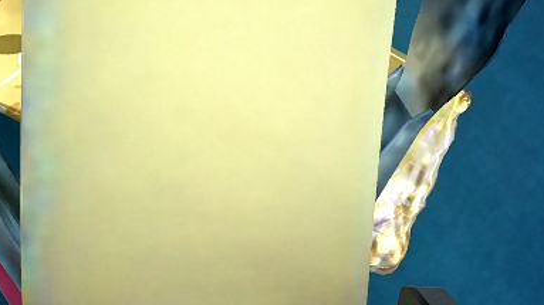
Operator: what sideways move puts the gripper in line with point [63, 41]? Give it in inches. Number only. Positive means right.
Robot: -0.7
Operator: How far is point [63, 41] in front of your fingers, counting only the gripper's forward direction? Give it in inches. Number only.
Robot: 0.2
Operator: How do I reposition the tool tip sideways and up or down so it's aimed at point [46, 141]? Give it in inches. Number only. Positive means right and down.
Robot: -0.9, -1.3
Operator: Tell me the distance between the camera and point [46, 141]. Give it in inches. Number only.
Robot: 5.9
